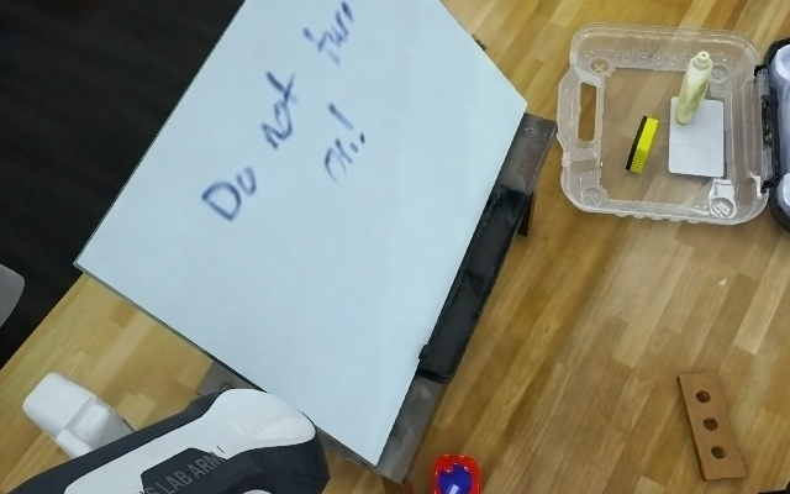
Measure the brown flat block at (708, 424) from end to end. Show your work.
Actual size ≈ 11.6 cm
Opposite edges: (694, 373), (724, 480)
Apparent size = √((724 − 694)² + (480 − 373)²) = 111 px
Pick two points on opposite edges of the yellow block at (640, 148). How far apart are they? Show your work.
Actual size ≈ 6.5 cm
Opposite edges: (633, 170), (650, 118)
Apparent size = √((650 − 633)² + (170 − 118)²) = 55 px
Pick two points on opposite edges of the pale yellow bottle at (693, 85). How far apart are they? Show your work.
Actual size ≈ 9.9 cm
Opposite edges: (681, 125), (705, 51)
Apparent size = √((705 − 681)² + (125 − 51)²) = 78 px
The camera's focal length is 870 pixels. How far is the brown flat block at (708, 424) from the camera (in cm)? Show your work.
Distance from the camera = focal length × actual size / apparent size = 870 × 11.6 / 111 = 90.9 cm
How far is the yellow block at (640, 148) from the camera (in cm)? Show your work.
Distance from the camera = focal length × actual size / apparent size = 870 × 6.5 / 55 = 102.8 cm
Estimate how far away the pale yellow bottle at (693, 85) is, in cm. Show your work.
Distance from the camera = focal length × actual size / apparent size = 870 × 9.9 / 78 = 110.4 cm
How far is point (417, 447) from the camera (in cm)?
73.6
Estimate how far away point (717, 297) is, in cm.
99.5
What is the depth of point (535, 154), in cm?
86.8
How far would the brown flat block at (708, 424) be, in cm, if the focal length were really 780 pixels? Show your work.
Distance from the camera = focal length × actual size / apparent size = 780 × 11.6 / 111 = 81.5 cm
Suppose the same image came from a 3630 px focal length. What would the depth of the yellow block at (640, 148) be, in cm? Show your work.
Distance from the camera = focal length × actual size / apparent size = 3630 × 6.5 / 55 = 429.0 cm
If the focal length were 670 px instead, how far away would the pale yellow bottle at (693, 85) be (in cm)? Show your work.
Distance from the camera = focal length × actual size / apparent size = 670 × 9.9 / 78 = 85.0 cm
